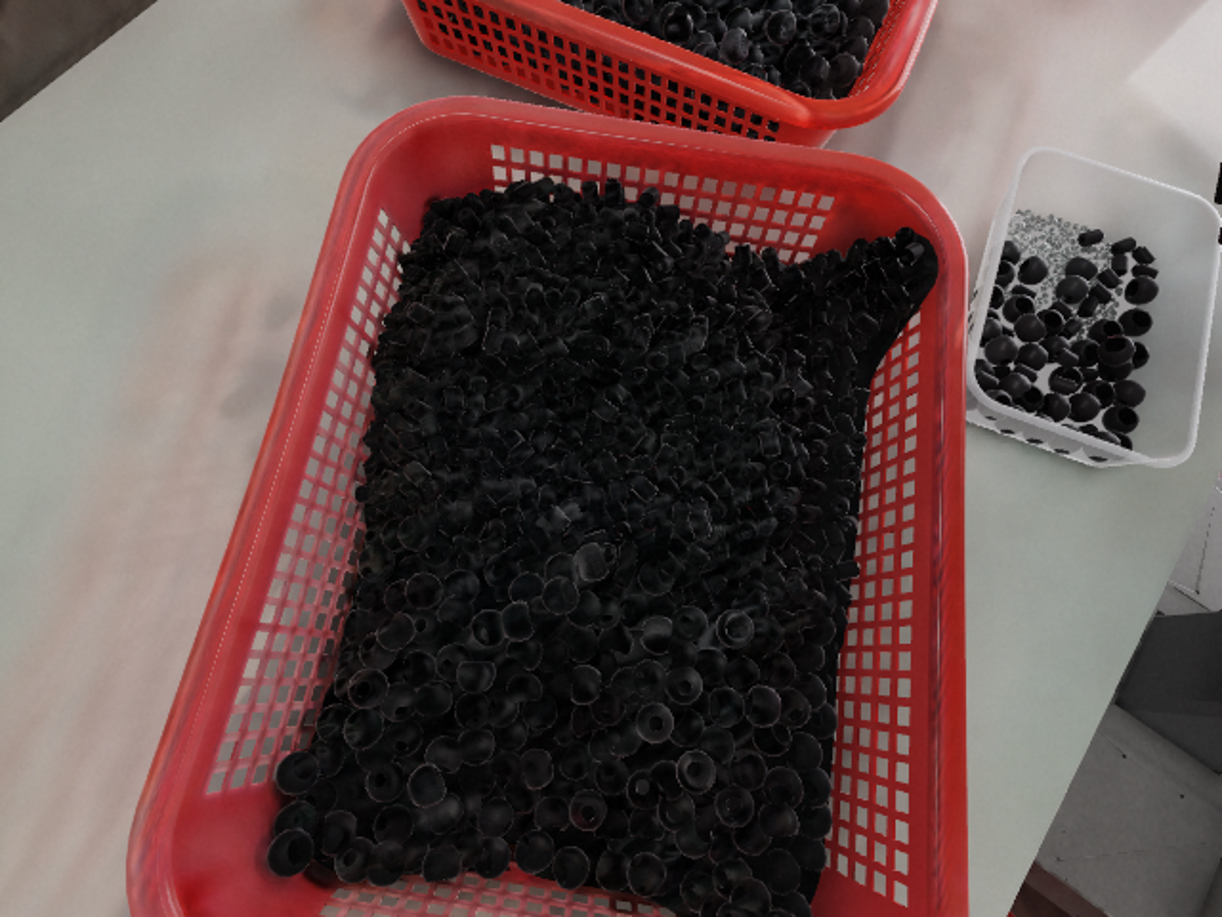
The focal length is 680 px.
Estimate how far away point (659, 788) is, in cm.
32.1
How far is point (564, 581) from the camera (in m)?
0.322
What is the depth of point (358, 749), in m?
0.317
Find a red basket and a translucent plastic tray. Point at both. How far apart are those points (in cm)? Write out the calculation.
Red basket: pixel (619, 41), depth ≈ 36.6 cm
Translucent plastic tray: pixel (1179, 339), depth ≈ 39.5 cm
Offset in the image plane ≈ 35.9 cm
Depth offset = 39.5 - 36.6 = 2.9 cm
Distance = sqrt(offset in the image plane^2 + depth offset^2) = sqrt(35.9^2 + 2.9^2) = 36.0 cm
